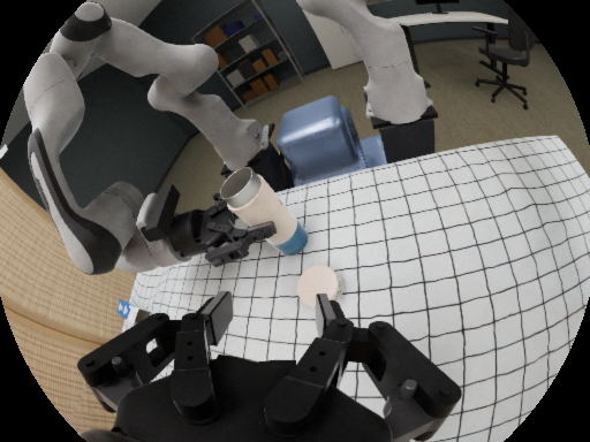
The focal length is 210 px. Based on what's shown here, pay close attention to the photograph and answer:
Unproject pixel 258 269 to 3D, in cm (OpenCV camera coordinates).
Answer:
(-6.8, 9.2, 38.4)

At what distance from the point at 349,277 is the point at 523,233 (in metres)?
0.297

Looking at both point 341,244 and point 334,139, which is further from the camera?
point 334,139

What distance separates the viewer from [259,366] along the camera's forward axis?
0.062 metres

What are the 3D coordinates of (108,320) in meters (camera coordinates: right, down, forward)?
(-0.809, 0.433, 0.580)

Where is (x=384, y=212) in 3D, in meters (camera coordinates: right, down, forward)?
(0.148, -0.014, 0.325)

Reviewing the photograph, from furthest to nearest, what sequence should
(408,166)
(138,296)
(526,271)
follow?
(138,296)
(408,166)
(526,271)

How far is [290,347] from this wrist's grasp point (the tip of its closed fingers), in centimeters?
19.2

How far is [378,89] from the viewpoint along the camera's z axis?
14.99 inches

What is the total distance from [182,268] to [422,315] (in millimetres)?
551

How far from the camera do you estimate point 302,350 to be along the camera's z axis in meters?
0.264

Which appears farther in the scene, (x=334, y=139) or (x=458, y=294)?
(x=334, y=139)

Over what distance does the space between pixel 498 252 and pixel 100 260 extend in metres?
0.552

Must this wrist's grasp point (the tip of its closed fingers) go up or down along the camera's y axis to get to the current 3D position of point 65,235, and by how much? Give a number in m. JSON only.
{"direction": "up", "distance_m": 0.039}

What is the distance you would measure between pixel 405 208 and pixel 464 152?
0.619ft

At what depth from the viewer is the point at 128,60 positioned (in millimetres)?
264

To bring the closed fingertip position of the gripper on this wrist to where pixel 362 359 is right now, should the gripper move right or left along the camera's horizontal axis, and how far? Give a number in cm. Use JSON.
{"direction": "right", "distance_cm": 4.8}

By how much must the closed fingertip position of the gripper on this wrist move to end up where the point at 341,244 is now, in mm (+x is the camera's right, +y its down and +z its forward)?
(91, -20, 199)

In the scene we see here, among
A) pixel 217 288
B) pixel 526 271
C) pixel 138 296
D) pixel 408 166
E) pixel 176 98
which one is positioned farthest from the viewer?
pixel 138 296

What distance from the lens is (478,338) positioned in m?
0.158

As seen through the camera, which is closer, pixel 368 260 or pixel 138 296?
pixel 368 260

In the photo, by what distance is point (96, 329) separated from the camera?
49.0 cm

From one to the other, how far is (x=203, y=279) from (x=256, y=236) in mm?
252

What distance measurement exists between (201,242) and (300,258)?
0.166m

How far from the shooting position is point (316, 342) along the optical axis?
7.0 cm

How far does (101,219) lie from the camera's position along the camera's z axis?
20.5 cm

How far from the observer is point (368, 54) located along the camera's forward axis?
31.7cm
